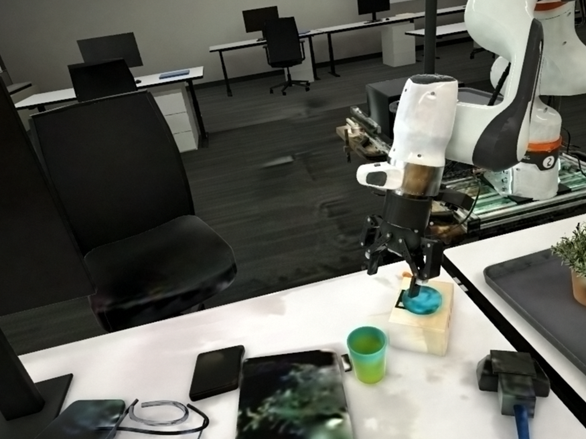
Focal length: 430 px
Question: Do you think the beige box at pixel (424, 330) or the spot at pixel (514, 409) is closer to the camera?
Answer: The spot at pixel (514, 409)

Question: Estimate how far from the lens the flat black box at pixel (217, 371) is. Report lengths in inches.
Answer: 30.9 inches

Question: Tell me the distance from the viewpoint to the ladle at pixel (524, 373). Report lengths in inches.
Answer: 24.9 inches

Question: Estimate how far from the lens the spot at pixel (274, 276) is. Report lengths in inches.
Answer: 92.0 inches

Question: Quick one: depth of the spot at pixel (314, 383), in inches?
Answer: 28.8 inches

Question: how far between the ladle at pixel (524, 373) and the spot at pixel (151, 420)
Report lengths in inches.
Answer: 23.3 inches

